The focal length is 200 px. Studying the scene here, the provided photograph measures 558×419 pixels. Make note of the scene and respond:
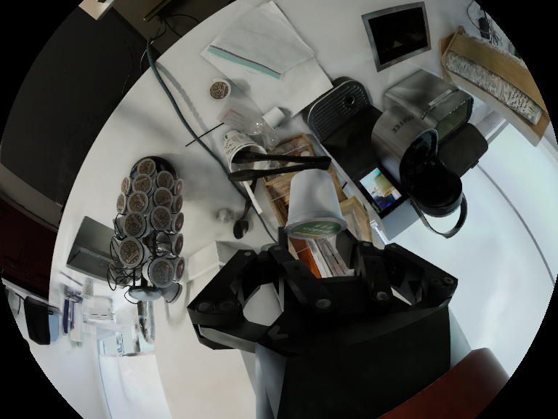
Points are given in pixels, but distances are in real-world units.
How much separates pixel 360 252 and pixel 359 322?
54mm

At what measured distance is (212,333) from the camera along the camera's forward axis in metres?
0.069

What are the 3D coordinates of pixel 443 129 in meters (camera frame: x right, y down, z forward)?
(0.522, -0.255, 0.435)

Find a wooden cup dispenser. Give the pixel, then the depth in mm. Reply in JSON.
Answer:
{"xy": [452, 76], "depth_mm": 416}

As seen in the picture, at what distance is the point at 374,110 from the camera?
0.465 meters

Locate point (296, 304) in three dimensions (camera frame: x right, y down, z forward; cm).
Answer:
(0.8, 4.1, 7.9)

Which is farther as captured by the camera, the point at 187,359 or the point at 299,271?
the point at 187,359

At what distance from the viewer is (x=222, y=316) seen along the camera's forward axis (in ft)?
0.222

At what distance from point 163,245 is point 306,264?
301 mm

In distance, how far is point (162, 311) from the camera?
2.648ft

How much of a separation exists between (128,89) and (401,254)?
1.445 metres

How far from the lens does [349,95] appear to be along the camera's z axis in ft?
1.430

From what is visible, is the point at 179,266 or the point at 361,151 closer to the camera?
the point at 179,266

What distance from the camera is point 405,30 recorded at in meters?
0.437

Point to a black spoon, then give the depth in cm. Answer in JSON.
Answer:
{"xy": [239, 232], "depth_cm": 77.9}

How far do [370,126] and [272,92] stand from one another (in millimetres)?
271

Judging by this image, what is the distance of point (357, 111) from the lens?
1.585ft

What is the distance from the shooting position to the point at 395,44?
0.438 metres

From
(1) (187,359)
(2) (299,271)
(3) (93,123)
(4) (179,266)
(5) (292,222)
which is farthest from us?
(3) (93,123)
